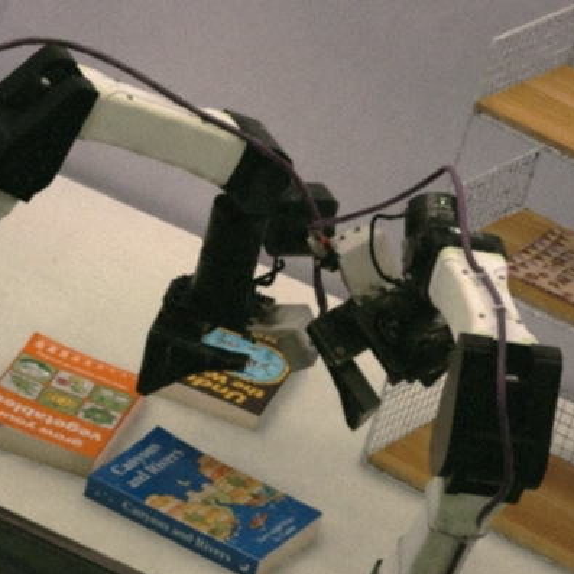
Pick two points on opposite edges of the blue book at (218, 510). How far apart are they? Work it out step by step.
Physical size ≈ 20.2 cm
Edge pixels: (115, 458), (297, 550)
Size in pixels = √((297 - 115)² + (550 - 458)²) = 204 px
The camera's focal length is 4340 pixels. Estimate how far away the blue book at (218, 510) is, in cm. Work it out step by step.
Distance = focal length · physical size / size in pixels = 4340 · 20.2 / 204 = 429.7 cm
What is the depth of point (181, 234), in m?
4.81
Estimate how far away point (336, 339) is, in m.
4.07
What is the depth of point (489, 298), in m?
3.82
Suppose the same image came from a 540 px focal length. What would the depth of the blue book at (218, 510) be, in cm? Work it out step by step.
Distance = focal length · physical size / size in pixels = 540 · 20.2 / 204 = 53.5 cm
